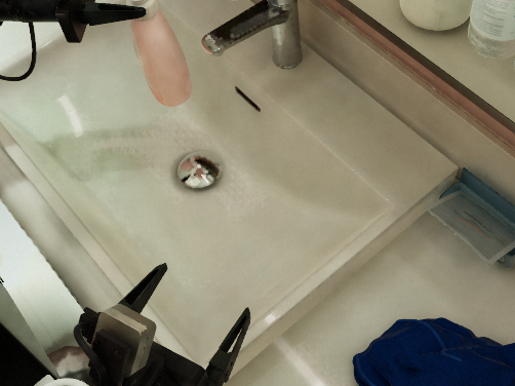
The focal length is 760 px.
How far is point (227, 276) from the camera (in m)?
1.015
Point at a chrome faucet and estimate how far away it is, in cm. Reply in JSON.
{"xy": [289, 54], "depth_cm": 108.1}
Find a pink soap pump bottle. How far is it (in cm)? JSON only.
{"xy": [159, 52], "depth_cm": 93.6}
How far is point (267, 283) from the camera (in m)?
0.975
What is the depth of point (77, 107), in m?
1.182
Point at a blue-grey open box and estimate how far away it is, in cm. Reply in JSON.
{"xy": [466, 180], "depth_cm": 99.2}
